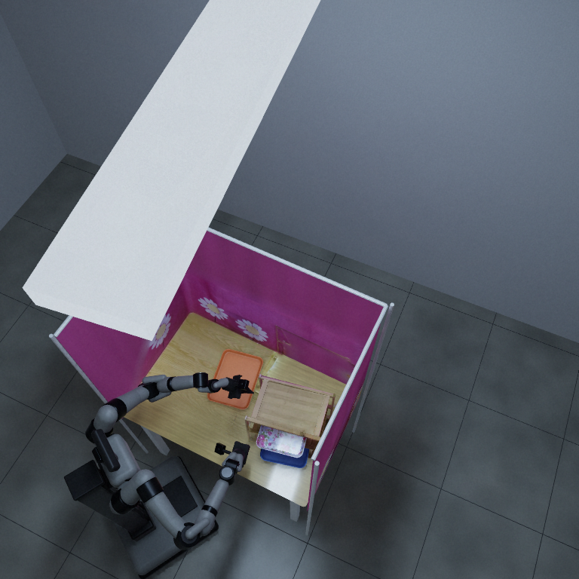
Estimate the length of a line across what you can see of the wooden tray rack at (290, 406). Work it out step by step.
Actual size ≈ 35.3 cm
Opposite edges: (254, 407), (324, 426)
Size in pixels = √((324 - 254)² + (426 - 407)²) = 73 px
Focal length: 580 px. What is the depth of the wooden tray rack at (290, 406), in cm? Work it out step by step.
Depth = focal length · actual size / size in pixels = 580 · 35.3 / 73 = 280.5 cm
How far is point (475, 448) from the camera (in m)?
3.57
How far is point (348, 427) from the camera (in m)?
3.64
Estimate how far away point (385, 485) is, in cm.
346.2
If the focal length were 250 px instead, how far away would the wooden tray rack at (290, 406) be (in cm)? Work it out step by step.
Depth = focal length · actual size / size in pixels = 250 · 35.3 / 73 = 120.9 cm
